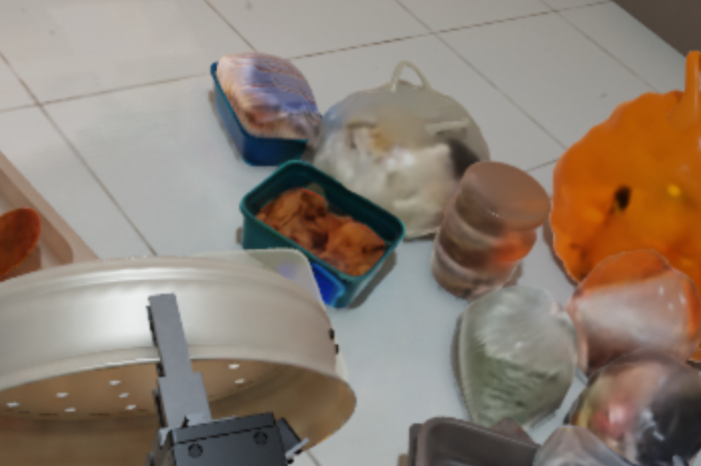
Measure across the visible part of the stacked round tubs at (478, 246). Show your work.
Actual size ≈ 19.2 cm
Edges: (455, 295), (518, 168)
Size in pixels = √((518 − 455)² + (295 − 168)²) = 142 px
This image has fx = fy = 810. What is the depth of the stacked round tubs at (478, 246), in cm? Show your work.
Depth = focal length × actual size / size in pixels = 810 × 19.2 / 142 = 109.5 cm
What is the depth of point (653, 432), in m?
0.882
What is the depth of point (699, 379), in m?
0.947
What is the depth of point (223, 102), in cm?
119.3
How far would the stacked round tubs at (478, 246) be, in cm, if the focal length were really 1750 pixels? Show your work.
Depth = focal length × actual size / size in pixels = 1750 × 19.2 / 142 = 236.6 cm
